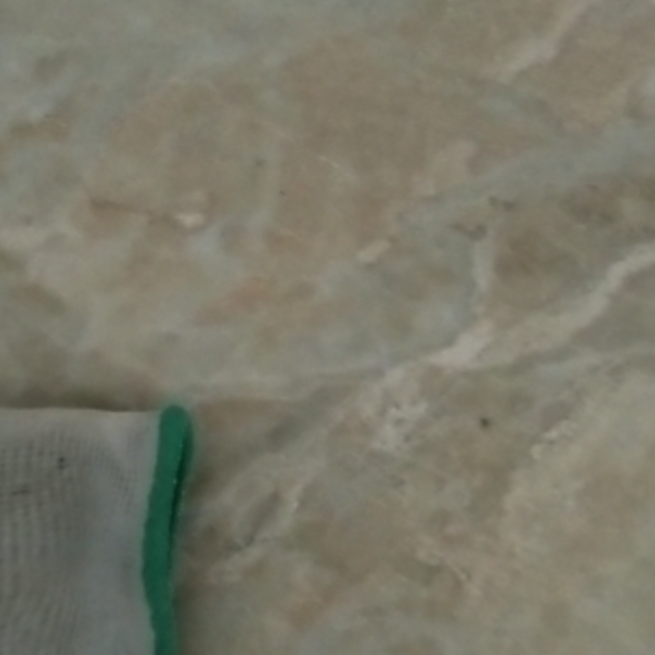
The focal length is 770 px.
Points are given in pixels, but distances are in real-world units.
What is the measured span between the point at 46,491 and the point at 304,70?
0.171 metres

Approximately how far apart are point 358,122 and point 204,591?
0.158 metres

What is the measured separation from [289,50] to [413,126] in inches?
2.01

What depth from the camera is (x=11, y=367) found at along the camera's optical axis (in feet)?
0.643

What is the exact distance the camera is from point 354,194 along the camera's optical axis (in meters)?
0.244

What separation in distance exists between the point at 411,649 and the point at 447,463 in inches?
1.90

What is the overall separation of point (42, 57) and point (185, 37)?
4.8 centimetres

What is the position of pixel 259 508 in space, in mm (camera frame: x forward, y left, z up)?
(184, 17, -44)

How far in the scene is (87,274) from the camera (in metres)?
0.216

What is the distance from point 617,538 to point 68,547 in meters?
0.130

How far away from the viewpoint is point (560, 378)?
217 mm

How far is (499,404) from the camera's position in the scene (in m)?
0.210

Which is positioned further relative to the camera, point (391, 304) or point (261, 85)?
point (261, 85)

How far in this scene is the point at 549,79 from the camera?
282mm

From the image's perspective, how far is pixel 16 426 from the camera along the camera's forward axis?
164 millimetres

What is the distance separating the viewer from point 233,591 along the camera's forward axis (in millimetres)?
172

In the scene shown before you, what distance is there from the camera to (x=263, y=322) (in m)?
0.214

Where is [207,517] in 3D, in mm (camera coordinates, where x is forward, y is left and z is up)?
(181, 29, -46)

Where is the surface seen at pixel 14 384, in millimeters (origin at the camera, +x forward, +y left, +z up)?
(193, 82, -15)
